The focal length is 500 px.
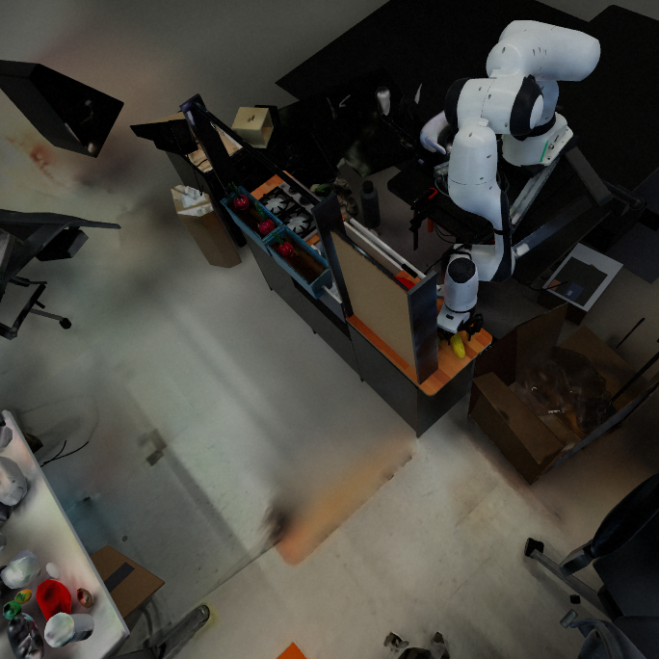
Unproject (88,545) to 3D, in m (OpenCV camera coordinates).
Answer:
(-1.004, 0.900, 2.057)

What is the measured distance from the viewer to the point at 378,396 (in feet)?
7.09

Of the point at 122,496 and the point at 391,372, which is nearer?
the point at 391,372

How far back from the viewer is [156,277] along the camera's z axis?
265.1 cm

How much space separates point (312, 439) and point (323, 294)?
715mm

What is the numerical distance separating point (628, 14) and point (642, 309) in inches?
44.80

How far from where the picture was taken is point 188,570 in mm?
1952

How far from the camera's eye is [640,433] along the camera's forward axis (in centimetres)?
193.1

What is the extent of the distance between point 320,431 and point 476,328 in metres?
0.89

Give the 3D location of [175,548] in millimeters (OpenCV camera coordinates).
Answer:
(-619, 883, 1998)

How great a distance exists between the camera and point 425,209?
1.66 m

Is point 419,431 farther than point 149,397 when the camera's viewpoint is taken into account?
No

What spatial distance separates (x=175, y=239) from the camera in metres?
2.75

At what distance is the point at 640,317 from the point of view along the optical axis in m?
2.14

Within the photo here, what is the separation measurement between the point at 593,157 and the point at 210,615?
2.10 meters

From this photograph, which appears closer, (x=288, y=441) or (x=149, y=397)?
(x=288, y=441)

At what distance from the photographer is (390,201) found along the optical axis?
2.63 meters

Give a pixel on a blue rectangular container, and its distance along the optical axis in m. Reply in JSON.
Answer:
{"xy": [305, 266], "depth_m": 1.664}
